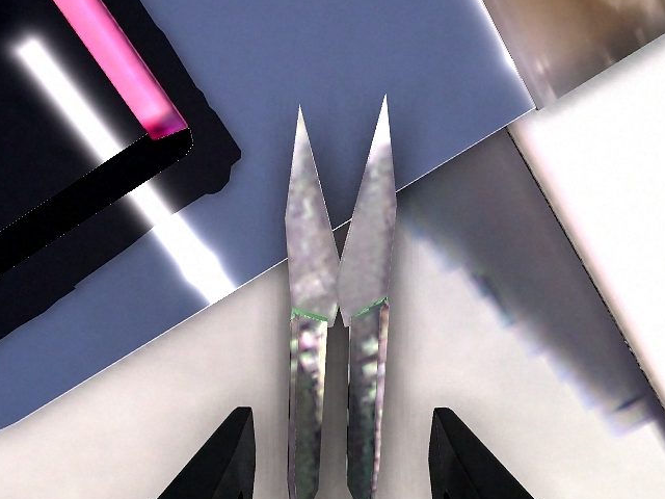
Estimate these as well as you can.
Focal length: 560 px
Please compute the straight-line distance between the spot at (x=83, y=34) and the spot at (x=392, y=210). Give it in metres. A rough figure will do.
Somewhere around 0.06 meters.
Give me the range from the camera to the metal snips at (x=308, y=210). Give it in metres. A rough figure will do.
The camera is 0.10 meters from the metal snips at (x=308, y=210).
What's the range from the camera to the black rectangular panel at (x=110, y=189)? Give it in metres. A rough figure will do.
0.10 meters from the camera.
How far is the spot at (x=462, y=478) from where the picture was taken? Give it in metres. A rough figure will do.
It's about 0.08 meters away.
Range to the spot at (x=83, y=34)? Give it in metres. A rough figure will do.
About 0.10 meters from the camera.
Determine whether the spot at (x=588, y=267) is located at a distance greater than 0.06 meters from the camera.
yes
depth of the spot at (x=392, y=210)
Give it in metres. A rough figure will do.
Somewhere near 0.10 meters.
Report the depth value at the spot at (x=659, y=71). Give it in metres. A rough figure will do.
Roughly 0.10 meters.
